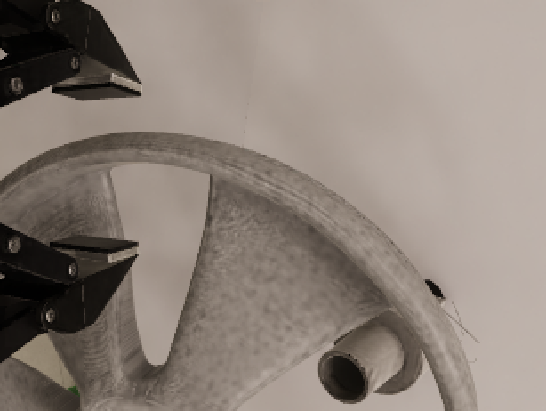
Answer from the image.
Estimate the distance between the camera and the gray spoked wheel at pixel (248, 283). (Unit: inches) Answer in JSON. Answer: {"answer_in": 8.1}
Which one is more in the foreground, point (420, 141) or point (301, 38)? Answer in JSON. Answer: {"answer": "point (420, 141)"}
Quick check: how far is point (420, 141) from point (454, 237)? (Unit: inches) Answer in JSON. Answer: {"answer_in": 3.0}
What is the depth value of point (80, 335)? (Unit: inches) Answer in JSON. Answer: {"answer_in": 8.3}
